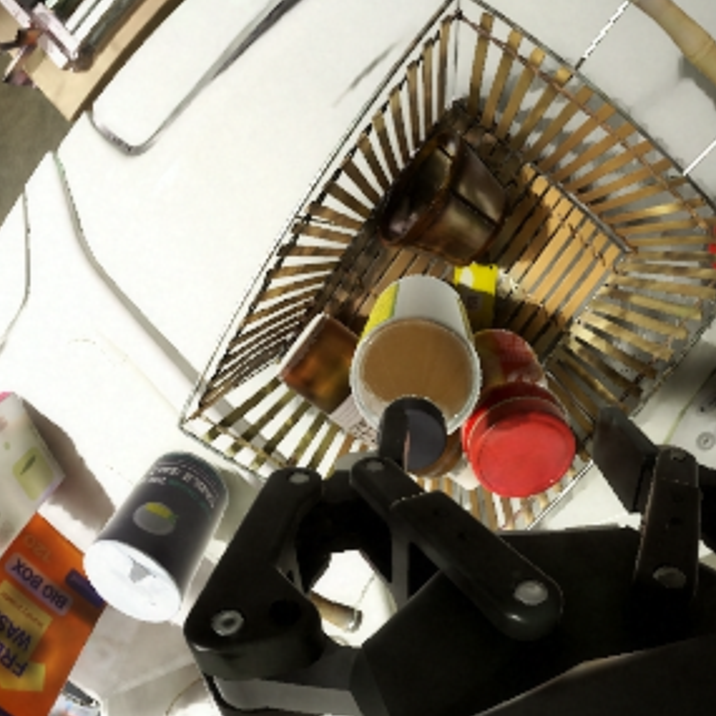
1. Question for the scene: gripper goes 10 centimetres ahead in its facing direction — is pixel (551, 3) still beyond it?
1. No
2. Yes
2
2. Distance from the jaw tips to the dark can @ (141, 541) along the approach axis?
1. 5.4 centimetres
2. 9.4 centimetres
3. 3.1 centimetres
2
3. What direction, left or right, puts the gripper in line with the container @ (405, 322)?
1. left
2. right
1
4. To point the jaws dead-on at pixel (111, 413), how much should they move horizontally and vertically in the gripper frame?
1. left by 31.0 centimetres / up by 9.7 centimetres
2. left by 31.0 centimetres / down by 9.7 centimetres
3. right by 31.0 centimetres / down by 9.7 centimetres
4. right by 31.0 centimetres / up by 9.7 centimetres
2
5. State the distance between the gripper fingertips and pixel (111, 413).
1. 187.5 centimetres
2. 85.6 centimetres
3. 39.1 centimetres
3
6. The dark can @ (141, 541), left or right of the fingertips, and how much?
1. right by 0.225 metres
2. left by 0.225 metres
2
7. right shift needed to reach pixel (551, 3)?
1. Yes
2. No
1
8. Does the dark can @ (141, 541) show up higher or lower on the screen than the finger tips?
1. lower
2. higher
1
